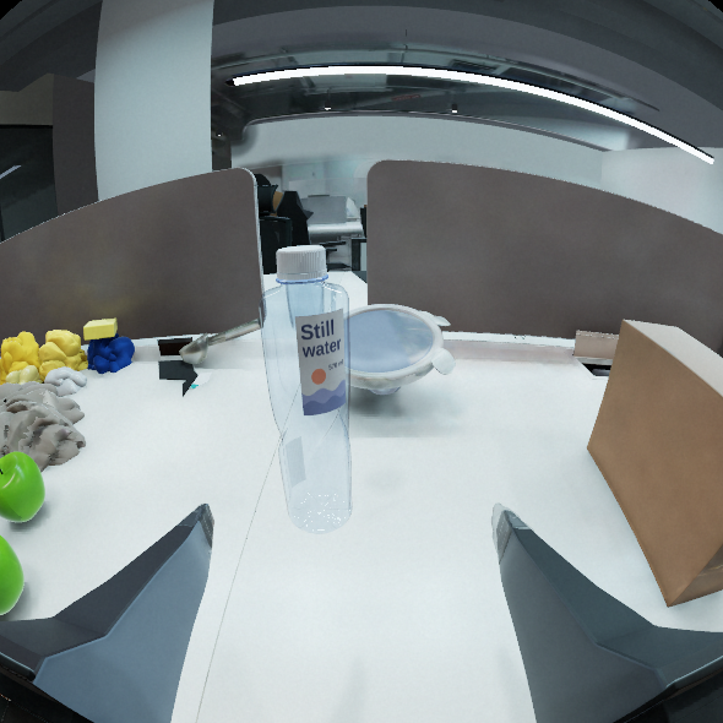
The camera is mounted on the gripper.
**Question:** What side-to-side motion aligns the claw with the green apple seen at (6, 490)?
**Answer:** left 36.7 cm

**Question:** Lateral offset, tool tip to the round food container seen at (397, 332)?
**Answer:** right 4.7 cm

**Question:** wrist view, how much up or down to line the jaws with pixel (297, 325)?
**Answer:** up 2.1 cm

**Question:** Estimate the camera's range to the green apple seen at (6, 490).
**Answer:** about 25.0 cm

